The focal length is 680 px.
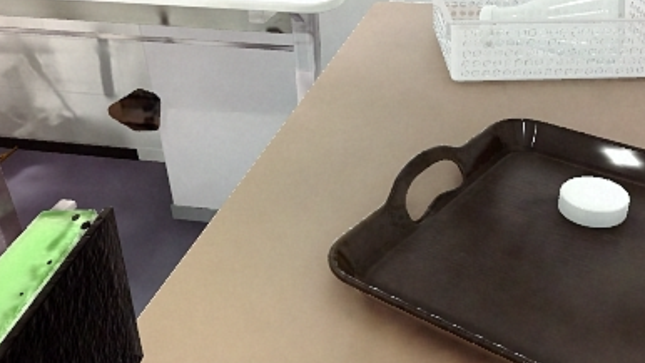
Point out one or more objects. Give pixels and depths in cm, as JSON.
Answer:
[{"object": "white plastic basket", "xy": [515, 57], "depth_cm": 75.2}]

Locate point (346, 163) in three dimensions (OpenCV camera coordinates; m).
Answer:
(0.023, -0.017, 0.622)

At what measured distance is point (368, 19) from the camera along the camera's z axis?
995 mm

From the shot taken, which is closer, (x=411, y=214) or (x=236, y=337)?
(x=236, y=337)

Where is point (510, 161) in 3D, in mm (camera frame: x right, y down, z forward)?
(170, -18, 599)

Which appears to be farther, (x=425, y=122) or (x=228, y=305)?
(x=425, y=122)

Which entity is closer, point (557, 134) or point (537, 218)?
point (537, 218)

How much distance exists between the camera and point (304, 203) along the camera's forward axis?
0.566 metres

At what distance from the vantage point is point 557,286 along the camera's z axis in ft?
1.456

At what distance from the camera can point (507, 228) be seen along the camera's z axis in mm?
506

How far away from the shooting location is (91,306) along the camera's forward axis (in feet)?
0.251

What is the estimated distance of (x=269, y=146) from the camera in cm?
65.8

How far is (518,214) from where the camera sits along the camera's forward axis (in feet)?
1.711

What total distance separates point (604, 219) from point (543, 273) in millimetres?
80

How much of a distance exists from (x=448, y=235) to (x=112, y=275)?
1.443 ft

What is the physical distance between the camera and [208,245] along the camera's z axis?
0.522 m

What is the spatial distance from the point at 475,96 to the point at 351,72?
15.7cm
